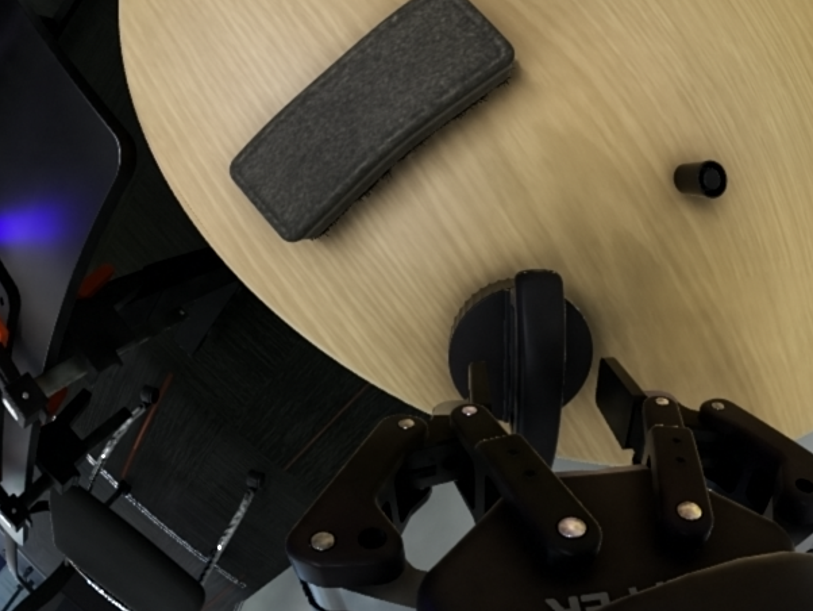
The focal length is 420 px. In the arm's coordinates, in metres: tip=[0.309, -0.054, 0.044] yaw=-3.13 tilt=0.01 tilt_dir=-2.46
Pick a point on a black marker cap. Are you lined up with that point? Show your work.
Black marker cap: at (715, 181)
Spot straight below the gripper: (534, 362)
Gap right in the image: about 0.086 m
Gap up in the image: about 0.085 m
Image right, in the arm's axes = (cos(yaw), sin(yaw)) = (cos(-3.13), sin(-3.13)) = (-1.000, -0.012)
Image up, in the arm's axes = (-sin(yaw), cos(yaw)) = (0.012, -1.000)
Move = gap right * image right + gap up * image up = 0.086 * (-1.000, -0.012) + 0.085 * (0.012, -1.000) = (-0.085, -0.086) m
New position = tip + move = (0.309, -0.054) + (-0.085, -0.086) = (0.224, -0.140) m
Distance to move = sqrt((-0.085)^2 + (-0.086)^2) = 0.121 m
Lined up (within 0.02 m)? 0.121 >= 0.02, so no
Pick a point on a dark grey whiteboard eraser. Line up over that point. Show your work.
Dark grey whiteboard eraser: at (376, 131)
Spot straight below the gripper: (534, 362)
Gap right in the image: about -0.064 m
Gap up in the image: about 0.102 m
Image right, in the arm's axes = (cos(yaw), sin(yaw)) = (cos(-3.13), sin(-3.13)) = (-1.000, -0.012)
Image up, in the arm's axes = (-sin(yaw), cos(yaw)) = (0.012, -1.000)
Move = gap right * image right + gap up * image up = -0.064 * (-1.000, -0.012) + 0.102 * (0.012, -1.000) = (0.065, -0.101) m
New position = tip + move = (0.309, -0.054) + (0.065, -0.101) = (0.374, -0.155) m
Distance to move = sqrt(0.065^2 + (-0.101)^2) = 0.120 m
Lined up before the move (within 0.02 m)? 0.120 >= 0.02, so no
